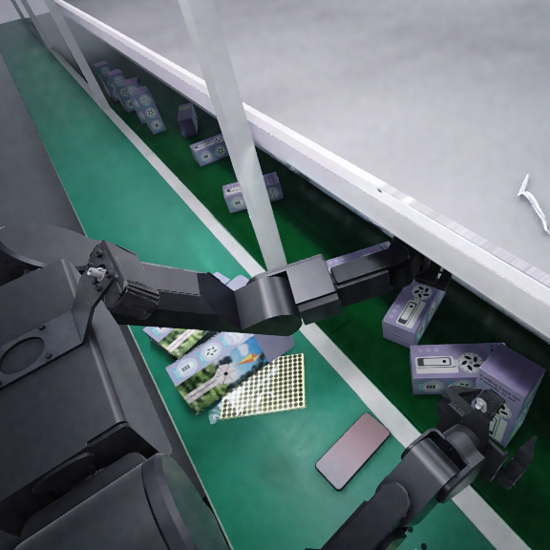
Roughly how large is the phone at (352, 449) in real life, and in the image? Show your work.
Actual size ≈ 14.7 cm
Opposite edges: (325, 480), (378, 421)
Size in the image = sqrt((378 - 325)^2 + (480 - 421)^2) = 79 px
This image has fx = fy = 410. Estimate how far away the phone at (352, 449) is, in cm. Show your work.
Distance = focal length * actual size / size in the image = 410 * 14.7 / 79 = 76.3 cm
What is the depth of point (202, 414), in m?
0.88
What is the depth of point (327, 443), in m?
0.80
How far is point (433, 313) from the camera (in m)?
0.99
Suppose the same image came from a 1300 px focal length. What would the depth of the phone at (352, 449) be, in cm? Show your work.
Distance = focal length * actual size / size in the image = 1300 * 14.7 / 79 = 241.9 cm
